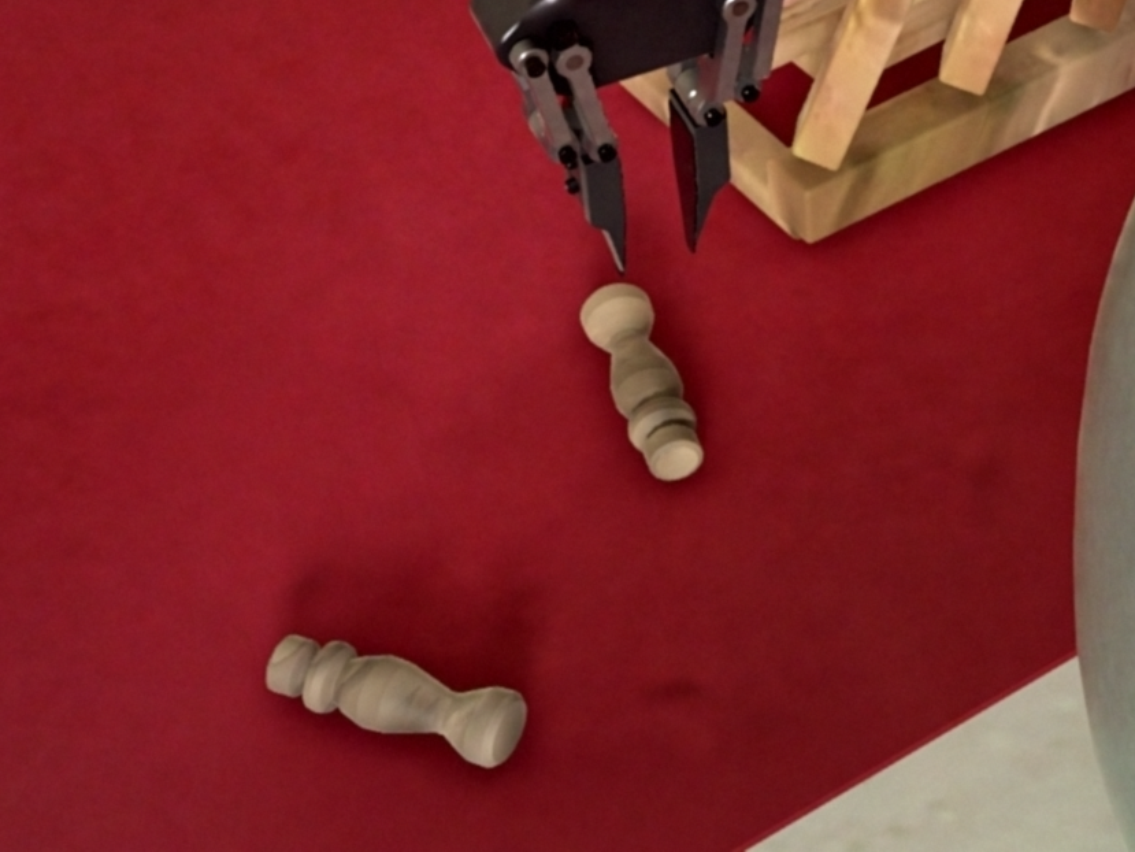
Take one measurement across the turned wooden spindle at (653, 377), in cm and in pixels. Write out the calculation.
True size ≈ 2.2 cm
Edges: (613, 394), (676, 368)
Size in pixels = √((676 − 613)² + (394 − 368)²) = 68 px
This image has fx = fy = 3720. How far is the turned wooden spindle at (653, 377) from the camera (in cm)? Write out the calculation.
Distance from the camera = focal length × true size / size in pixels = 3720 × 2.2 / 68 = 120.4 cm
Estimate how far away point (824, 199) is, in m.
1.241
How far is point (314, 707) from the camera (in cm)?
109.4
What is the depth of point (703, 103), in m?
1.116
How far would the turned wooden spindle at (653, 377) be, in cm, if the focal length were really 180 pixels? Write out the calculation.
Distance from the camera = focal length × true size / size in pixels = 180 × 2.2 / 68 = 5.8 cm
